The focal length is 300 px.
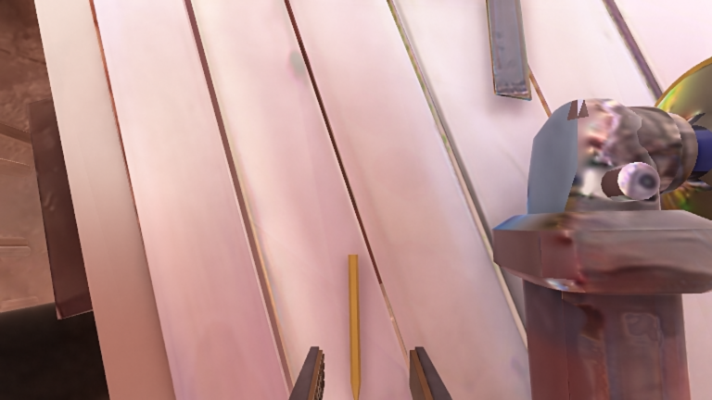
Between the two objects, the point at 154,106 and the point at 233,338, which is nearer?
the point at 233,338

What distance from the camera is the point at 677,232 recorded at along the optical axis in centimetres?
11.8

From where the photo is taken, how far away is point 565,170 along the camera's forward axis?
5.56 inches

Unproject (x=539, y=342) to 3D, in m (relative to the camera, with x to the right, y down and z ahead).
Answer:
(0.093, 0.072, 0.151)

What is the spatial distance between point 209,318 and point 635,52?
0.357m

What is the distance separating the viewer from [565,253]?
0.407 ft

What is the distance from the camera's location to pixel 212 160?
0.688 feet

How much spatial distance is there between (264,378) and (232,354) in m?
0.026

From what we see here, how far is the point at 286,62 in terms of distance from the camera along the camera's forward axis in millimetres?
217

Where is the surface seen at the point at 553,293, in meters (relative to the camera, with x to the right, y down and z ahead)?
(0.093, 0.044, 0.140)

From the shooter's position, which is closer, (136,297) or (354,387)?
(354,387)

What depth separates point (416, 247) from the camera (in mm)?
194

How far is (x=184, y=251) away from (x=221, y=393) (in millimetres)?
93

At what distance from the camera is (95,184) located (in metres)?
0.214

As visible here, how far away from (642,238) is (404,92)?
15.3 centimetres

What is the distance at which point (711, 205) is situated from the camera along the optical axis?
15.0 cm

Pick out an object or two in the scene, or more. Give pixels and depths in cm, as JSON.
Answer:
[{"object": "yellow pencil", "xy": [356, 383], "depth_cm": 17.6}, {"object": "combination square", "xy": [510, 32], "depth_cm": 21.0}]
